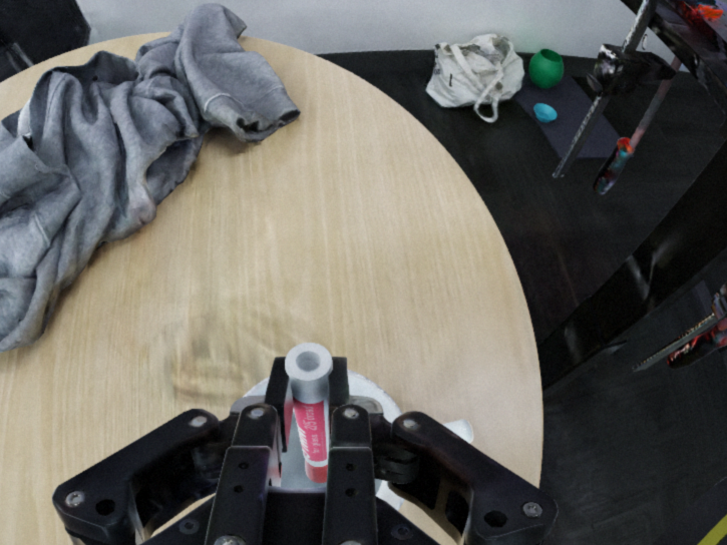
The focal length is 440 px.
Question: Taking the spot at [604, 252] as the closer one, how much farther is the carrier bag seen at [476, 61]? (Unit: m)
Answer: approximately 0.22 m

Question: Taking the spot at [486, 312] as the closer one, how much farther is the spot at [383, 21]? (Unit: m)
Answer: approximately 1.09 m

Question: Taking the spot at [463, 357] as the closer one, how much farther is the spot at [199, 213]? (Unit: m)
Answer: approximately 0.05 m

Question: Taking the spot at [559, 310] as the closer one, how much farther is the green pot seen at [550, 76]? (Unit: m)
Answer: approximately 0.38 m

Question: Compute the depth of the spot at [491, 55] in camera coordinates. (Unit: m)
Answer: approximately 1.52 m

